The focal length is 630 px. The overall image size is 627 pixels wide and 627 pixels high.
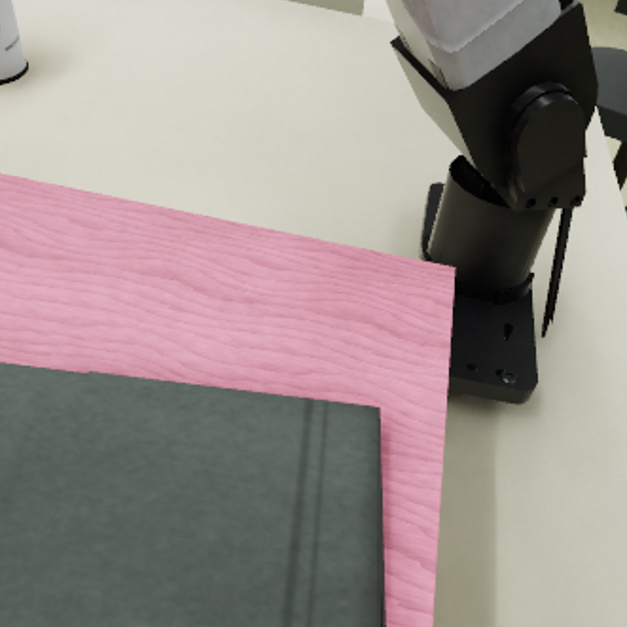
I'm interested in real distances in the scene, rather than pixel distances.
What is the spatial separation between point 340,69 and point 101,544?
62.5 cm

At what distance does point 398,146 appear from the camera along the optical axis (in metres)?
0.562

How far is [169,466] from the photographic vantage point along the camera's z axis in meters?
0.143

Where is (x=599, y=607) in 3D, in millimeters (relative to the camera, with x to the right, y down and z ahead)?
(122, 126, 243)

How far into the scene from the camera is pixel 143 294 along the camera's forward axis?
204 millimetres

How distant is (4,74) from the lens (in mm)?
561

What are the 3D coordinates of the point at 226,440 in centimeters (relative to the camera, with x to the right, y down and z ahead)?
(-2.1, 3.2, 15.0)

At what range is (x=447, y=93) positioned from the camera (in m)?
0.282

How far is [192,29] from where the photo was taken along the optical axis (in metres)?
0.713

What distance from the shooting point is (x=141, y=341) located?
0.615 feet

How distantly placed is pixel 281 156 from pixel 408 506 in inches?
16.19

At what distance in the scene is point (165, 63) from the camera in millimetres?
637

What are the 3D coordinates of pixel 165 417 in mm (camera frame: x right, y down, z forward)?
(-36, 27, 154)

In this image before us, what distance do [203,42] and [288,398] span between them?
601 millimetres

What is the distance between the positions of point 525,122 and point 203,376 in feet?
0.605

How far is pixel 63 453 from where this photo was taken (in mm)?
143
